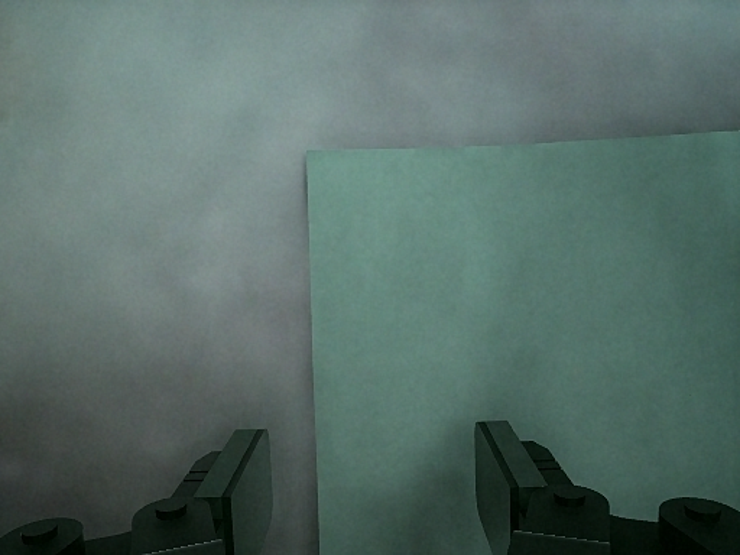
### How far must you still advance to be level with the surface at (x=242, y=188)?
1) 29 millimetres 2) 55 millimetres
1)

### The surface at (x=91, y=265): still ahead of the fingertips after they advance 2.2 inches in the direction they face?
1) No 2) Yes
1)

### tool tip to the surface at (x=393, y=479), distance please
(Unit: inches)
0.6 inches.

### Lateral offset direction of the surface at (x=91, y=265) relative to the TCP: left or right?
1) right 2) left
2)

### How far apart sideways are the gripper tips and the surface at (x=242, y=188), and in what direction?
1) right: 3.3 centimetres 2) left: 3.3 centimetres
2)

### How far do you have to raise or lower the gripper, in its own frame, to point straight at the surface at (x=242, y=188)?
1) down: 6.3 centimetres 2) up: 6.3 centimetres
2)

